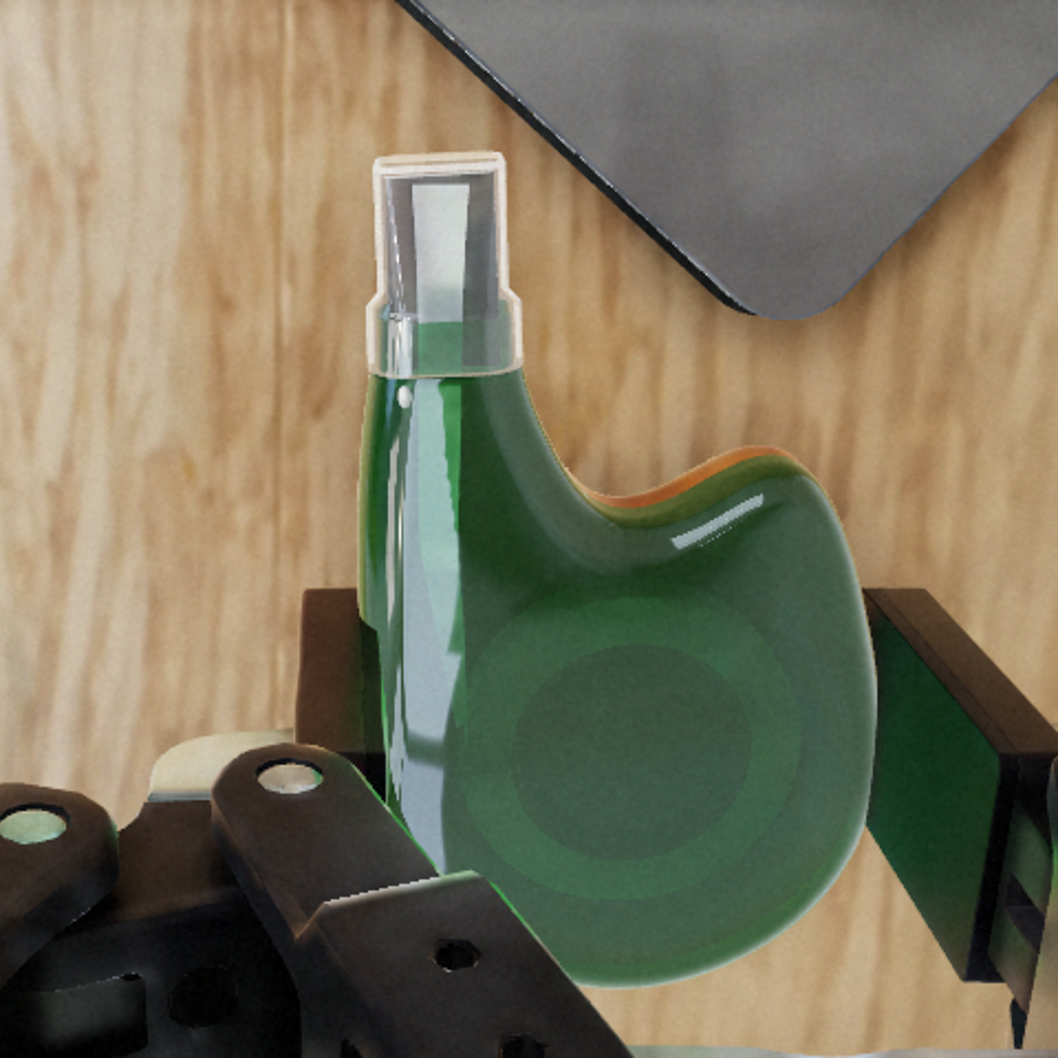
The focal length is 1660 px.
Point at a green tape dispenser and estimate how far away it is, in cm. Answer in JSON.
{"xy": [655, 728], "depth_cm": 15.5}
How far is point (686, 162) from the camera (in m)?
0.18
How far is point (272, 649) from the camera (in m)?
0.20
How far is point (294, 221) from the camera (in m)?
0.19
